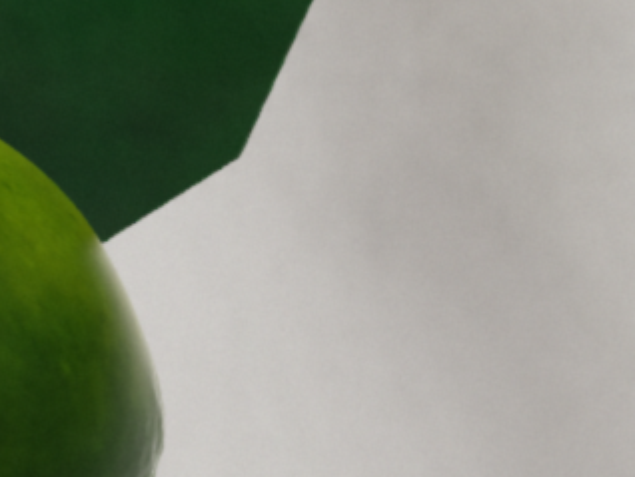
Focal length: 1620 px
The segment joining the surface at (594, 274) and the surface at (98, 188) has a length of 20.3 centimeters.
Seen from the camera, the surface at (558, 262) lies at a depth of 38.5 centimeters.
From the lens, the surface at (40, 206) is about 15.7 centimeters away.
A string stretched from the surface at (40, 206) to the surface at (422, 76) would measure 26.6 centimeters.
The straight-line distance between the surface at (558, 262) and the surface at (528, 40) is 7.7 centimeters.
